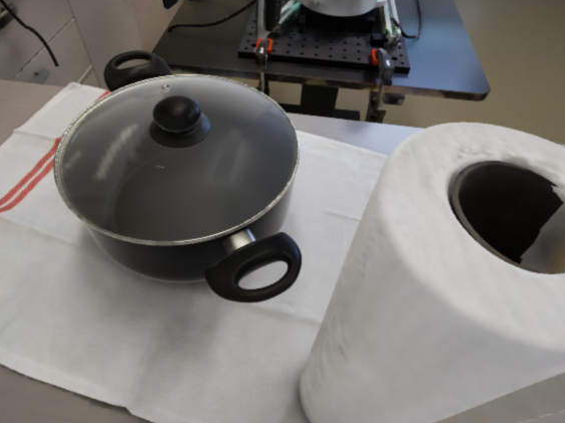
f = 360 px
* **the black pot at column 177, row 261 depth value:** 33 centimeters
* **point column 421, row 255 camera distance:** 11 centimeters
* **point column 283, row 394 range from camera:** 34 centimeters
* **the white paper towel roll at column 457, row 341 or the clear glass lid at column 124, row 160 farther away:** The clear glass lid
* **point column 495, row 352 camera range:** 10 centimeters
